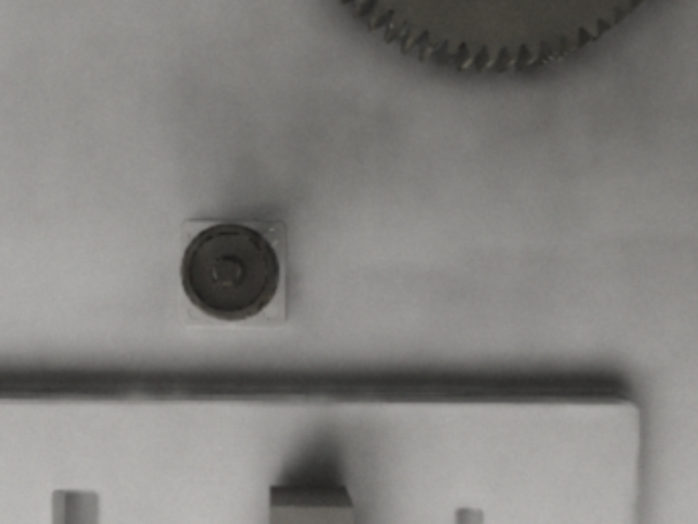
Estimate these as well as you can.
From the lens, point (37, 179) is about 17.0 centimeters away.
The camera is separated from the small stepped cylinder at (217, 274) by 13.9 centimeters.
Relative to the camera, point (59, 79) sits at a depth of 17.1 centimeters.
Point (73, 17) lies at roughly 17.2 centimeters from the camera.
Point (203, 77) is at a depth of 17.3 centimeters.
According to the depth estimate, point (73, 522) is 17.2 centimeters from the camera.
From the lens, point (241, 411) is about 16.4 centimeters away.
